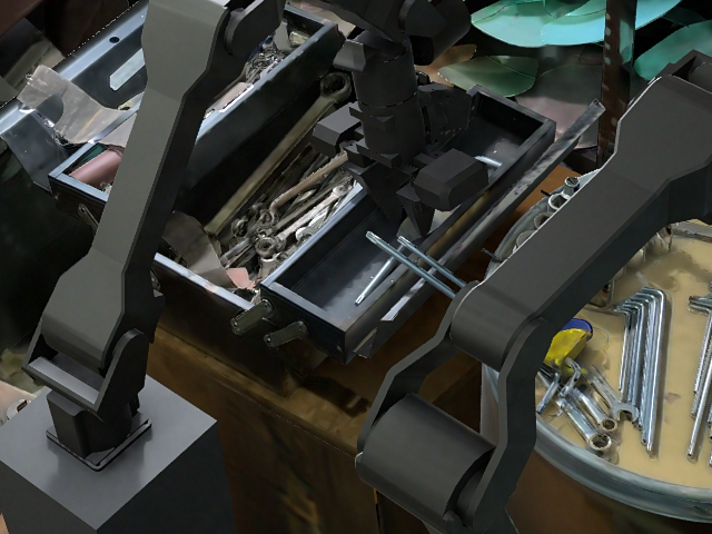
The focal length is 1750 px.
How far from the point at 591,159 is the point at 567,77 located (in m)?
0.151

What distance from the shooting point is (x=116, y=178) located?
4.442 ft

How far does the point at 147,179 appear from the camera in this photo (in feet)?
4.394

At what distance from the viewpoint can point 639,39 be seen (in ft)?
6.967

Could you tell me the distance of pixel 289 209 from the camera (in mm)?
1854

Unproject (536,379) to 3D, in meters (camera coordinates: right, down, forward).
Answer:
(0.153, 0.096, 1.484)

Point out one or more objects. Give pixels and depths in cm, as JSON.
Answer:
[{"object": "round tool platform", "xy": [620, 472], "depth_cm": 140.5}, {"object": "sandpaper strip", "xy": [42, 83], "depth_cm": 178.0}, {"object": "spanner", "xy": [326, 97], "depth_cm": 189.9}, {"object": "long screwdriver rods", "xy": [441, 285], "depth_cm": 151.3}]

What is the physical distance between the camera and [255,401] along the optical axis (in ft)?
5.680

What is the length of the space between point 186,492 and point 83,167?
1.389 ft

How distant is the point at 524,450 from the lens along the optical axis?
943 mm

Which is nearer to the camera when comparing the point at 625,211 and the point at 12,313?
the point at 625,211

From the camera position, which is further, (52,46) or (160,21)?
(52,46)

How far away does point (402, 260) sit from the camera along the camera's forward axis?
1526 mm

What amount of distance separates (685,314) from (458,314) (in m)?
0.640

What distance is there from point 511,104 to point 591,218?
81.0 centimetres

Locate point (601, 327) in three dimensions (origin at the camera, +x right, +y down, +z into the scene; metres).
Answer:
(0.214, 0.053, 1.528)

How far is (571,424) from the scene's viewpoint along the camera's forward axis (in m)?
1.455

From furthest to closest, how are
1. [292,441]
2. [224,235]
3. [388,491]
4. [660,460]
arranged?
[224,235] → [292,441] → [660,460] → [388,491]
